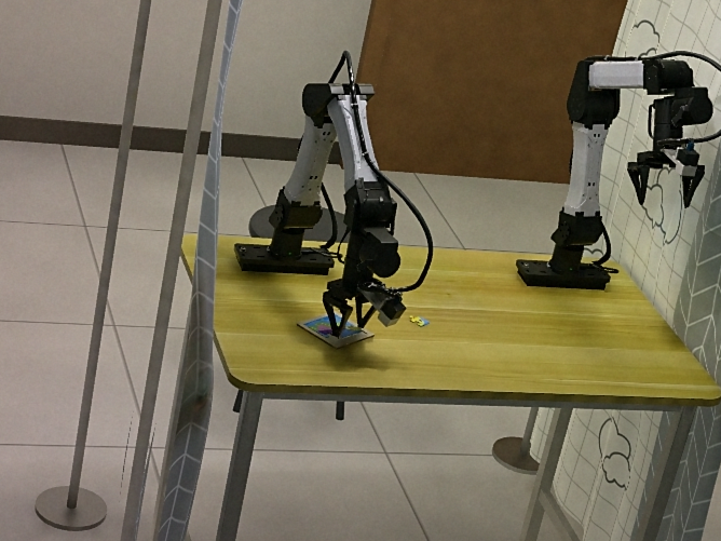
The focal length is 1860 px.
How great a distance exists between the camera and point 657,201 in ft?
13.020

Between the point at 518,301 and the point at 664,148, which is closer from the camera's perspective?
the point at 664,148

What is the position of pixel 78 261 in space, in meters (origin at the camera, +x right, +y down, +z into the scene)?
(-0.799, -0.024, 5.270)

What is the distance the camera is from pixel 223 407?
4.702 metres

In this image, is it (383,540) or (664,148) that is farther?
(383,540)

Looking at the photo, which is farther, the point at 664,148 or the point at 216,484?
the point at 216,484

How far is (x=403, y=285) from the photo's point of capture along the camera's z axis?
150.01 inches

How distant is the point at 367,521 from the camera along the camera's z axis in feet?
14.310

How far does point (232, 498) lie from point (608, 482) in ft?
3.557

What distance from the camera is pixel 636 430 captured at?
4.116m

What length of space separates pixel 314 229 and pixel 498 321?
1011mm

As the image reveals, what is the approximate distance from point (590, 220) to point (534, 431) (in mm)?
929

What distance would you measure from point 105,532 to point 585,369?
1182mm

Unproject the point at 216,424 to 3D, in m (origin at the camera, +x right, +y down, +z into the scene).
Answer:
(-0.357, 0.383, 4.620)

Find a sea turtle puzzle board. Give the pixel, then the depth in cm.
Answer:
(343, 341), 353.4 cm

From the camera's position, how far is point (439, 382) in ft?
11.375

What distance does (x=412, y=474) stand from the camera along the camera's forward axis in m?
4.586

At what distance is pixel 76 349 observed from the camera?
4823 mm
